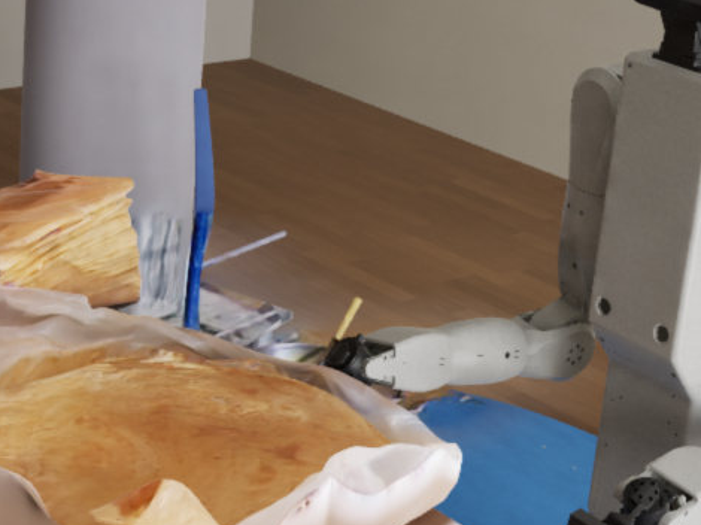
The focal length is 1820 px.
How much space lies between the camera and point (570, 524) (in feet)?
7.55

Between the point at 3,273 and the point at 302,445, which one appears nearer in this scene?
the point at 302,445

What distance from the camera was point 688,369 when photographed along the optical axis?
105.55 inches

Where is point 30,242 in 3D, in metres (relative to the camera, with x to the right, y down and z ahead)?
(-0.472, -0.030, 2.689)

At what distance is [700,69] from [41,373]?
100.2 centimetres

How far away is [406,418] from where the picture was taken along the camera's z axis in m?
2.45

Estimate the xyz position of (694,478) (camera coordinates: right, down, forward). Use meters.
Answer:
(0.460, 0.288, 2.441)

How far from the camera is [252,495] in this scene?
2.21m

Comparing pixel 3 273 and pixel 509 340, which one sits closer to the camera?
pixel 3 273

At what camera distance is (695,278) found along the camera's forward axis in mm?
2621

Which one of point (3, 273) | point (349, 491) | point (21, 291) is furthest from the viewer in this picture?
point (3, 273)

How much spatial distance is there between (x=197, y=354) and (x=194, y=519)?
0.67m

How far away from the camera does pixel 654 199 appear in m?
2.64

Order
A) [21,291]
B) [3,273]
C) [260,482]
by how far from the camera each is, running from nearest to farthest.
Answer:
[260,482]
[21,291]
[3,273]

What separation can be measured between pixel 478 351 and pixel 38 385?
0.74 meters

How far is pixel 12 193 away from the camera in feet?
9.50

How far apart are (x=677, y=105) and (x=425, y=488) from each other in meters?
0.73

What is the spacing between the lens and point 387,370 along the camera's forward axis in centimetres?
273.7

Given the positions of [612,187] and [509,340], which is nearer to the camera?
[612,187]

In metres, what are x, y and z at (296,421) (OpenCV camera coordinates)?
(-0.072, 0.210, 2.413)

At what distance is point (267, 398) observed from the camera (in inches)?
97.33

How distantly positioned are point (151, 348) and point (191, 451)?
29.2 centimetres

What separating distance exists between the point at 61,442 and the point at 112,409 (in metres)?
0.12
